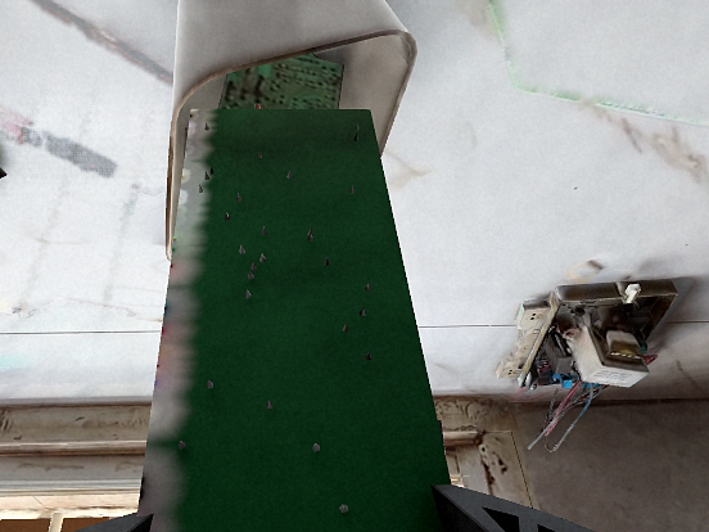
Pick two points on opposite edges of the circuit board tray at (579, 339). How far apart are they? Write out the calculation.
Actual size ≈ 7.8 cm
Edges: (547, 300), (616, 385)
Size in the image = √((616 − 547)² + (385 − 300)²) = 109 px
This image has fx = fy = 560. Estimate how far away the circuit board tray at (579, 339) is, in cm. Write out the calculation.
Depth = focal length × actual size ÷ size in the image = 560 × 7.8 ÷ 109 = 40.1 cm
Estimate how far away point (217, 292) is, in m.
0.143
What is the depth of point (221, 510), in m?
0.110
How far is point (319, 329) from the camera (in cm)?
13.6
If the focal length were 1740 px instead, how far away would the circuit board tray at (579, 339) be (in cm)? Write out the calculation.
Depth = focal length × actual size ÷ size in the image = 1740 × 7.8 ÷ 109 = 124.5 cm
